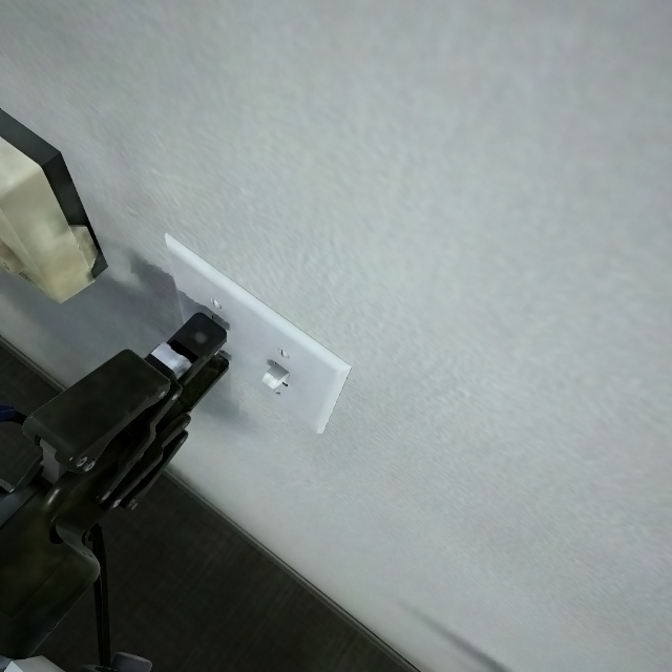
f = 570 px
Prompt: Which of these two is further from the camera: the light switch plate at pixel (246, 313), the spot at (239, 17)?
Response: The light switch plate at pixel (246, 313) is the farther one.

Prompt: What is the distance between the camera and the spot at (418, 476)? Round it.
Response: Estimated at 13 inches.

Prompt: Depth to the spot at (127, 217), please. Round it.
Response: It's 12 inches away.

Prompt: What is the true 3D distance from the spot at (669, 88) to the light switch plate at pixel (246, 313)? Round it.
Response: Just about 8 inches.

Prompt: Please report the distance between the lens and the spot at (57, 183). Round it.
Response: The depth is 12 inches.

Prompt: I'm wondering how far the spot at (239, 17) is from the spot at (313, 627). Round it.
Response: It comes to 57 inches.

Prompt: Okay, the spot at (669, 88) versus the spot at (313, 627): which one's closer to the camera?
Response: The nearer one is the spot at (669, 88).

